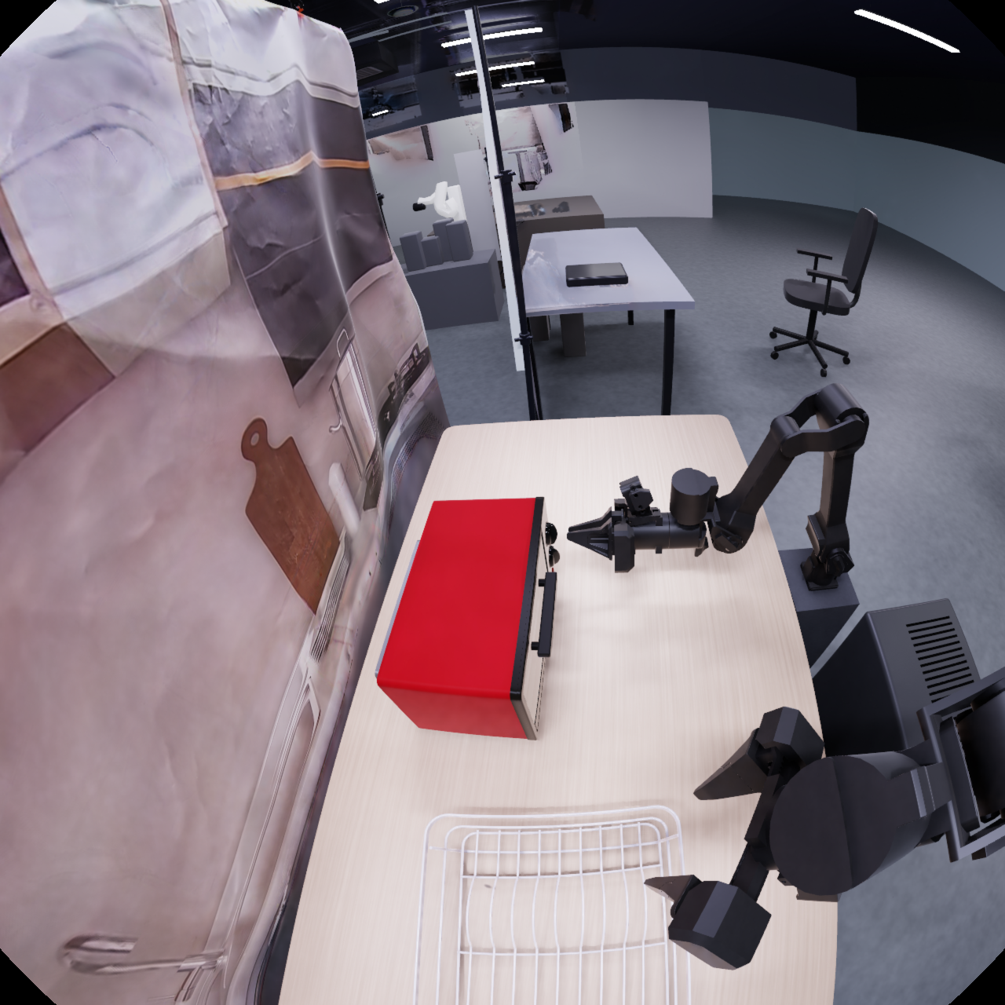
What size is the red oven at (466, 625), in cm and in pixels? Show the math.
True size ≈ 35.1 cm
Opposite edges: (455, 732), (481, 499)
Size in pixels = √((481 − 455)² + (732 − 499)²) = 234 px
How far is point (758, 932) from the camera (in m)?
0.15
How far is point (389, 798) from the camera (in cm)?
57.6
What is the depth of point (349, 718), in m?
0.68
